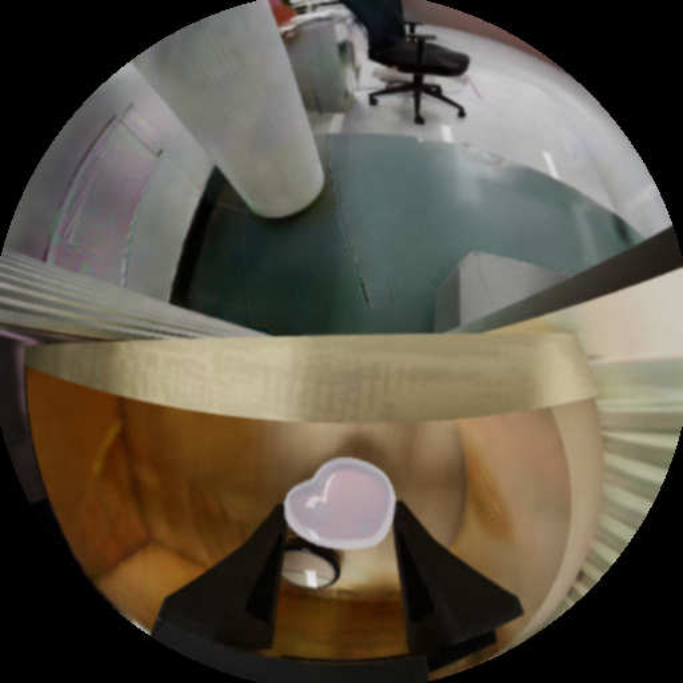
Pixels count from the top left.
- distant one of the pink heart-shaped container at (339, 487), pixel (212, 554): pixel (212, 554)
- distant one of the office chair at (419, 78), pixel (484, 510): the office chair at (419, 78)
- distant one of pixel (200, 500), pixel (551, 274): pixel (551, 274)
- viewer distance to pixel (268, 495): 5.5 inches
- the office chair at (419, 78) distance from the pink heart-shaped container at (339, 487): 77.9 inches
